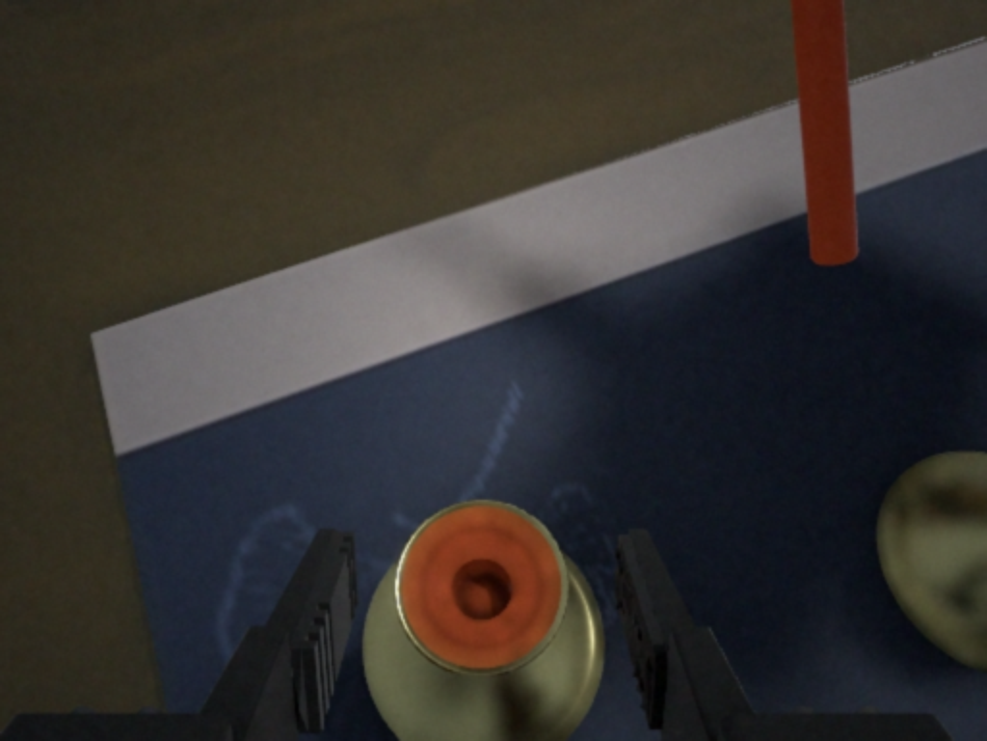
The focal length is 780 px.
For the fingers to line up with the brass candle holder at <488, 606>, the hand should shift 1 mm right.
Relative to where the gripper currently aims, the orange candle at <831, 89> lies 82 mm right and 92 mm up.
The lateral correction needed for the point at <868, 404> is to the right.
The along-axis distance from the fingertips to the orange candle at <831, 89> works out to 58 mm.
